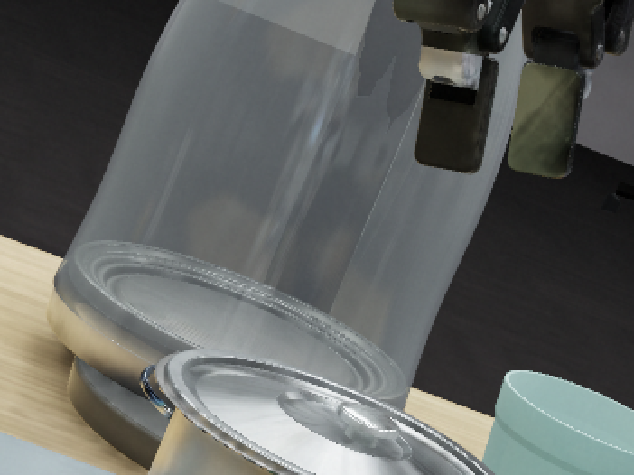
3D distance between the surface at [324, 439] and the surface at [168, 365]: 6 cm
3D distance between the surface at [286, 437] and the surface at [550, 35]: 19 cm
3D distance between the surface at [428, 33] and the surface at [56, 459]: 20 cm
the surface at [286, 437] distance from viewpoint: 76 cm
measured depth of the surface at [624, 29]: 87 cm
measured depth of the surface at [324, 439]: 77 cm
